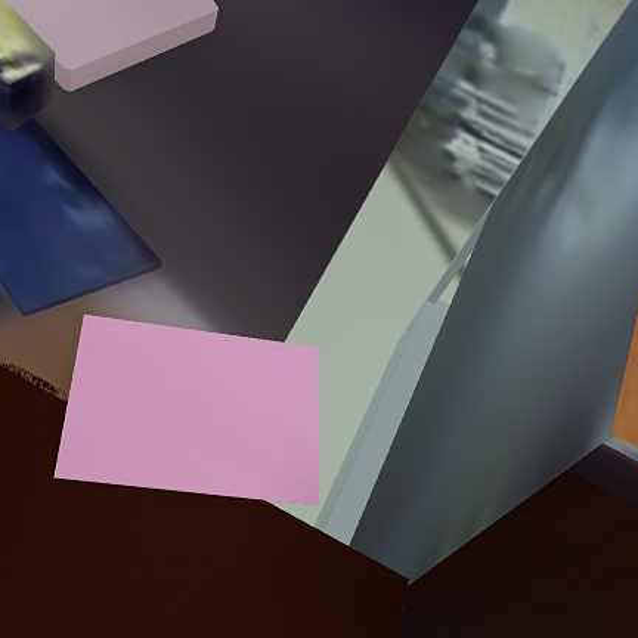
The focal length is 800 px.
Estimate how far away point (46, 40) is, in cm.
55.3
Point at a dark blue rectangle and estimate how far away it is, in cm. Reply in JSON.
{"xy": [21, 177], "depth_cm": 50.2}
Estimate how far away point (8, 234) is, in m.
0.48
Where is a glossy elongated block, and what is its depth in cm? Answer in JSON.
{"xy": [9, 61], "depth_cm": 50.1}
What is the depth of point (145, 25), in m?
0.58
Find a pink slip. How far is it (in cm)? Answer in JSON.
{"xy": [226, 424], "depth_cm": 44.7}
